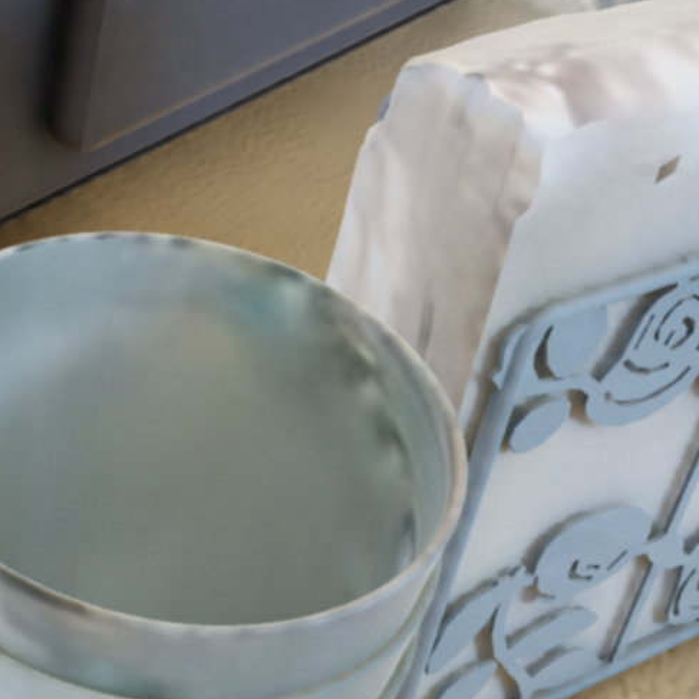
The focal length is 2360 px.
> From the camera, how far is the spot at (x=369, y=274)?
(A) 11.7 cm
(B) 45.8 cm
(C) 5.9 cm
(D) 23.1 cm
B
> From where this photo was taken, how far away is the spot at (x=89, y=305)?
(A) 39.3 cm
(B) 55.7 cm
A
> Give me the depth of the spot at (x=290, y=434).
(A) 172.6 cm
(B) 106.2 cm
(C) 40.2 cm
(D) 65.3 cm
C
